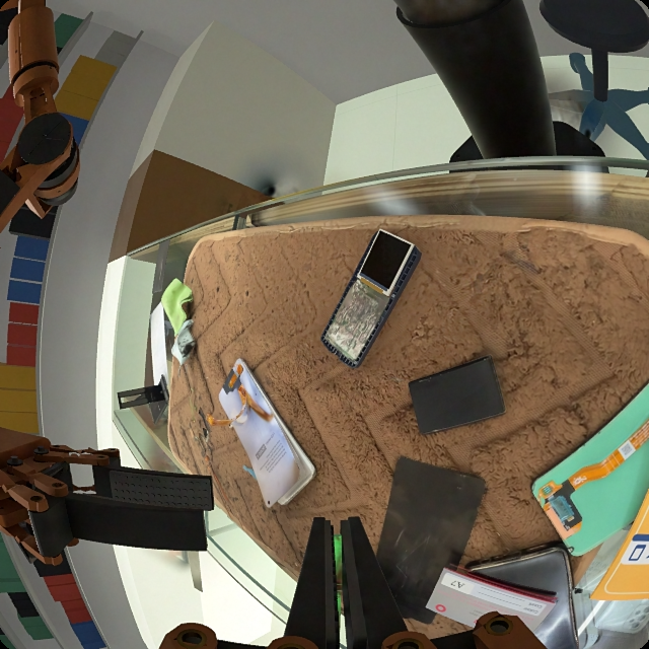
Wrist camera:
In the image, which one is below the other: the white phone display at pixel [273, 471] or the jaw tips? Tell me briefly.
In the image, the jaw tips are below the white phone display at pixel [273, 471].

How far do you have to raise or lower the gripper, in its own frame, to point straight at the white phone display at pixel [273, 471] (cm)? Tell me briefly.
Move 4.2 cm down.

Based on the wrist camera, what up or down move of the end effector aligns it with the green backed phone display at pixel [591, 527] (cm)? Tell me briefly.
You need 4.6 cm down.

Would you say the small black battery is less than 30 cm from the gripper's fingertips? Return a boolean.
True

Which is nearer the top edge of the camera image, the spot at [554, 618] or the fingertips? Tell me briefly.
The fingertips are nearer the top of the camera image than the spot at [554, 618].

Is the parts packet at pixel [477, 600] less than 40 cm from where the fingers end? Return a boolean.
True

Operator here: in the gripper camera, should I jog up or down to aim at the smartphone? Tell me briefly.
Down, in the camera frame.

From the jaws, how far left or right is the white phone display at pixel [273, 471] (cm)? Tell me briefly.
About 5.8 cm left.

